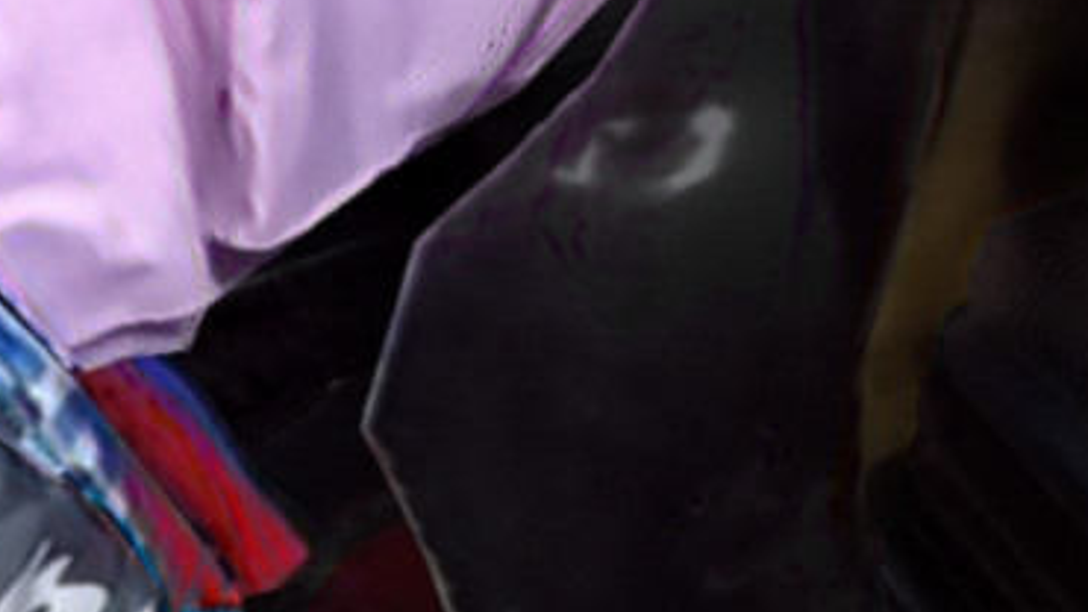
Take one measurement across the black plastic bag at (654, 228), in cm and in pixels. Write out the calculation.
Real span ≈ 15.4 cm
Edge pixels: (438, 218), (902, 240)
Span in pixels = √((902 - 438)² + (240 - 218)²) = 465 px
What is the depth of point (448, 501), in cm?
50.0
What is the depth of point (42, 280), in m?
0.51
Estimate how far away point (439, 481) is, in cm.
49.5
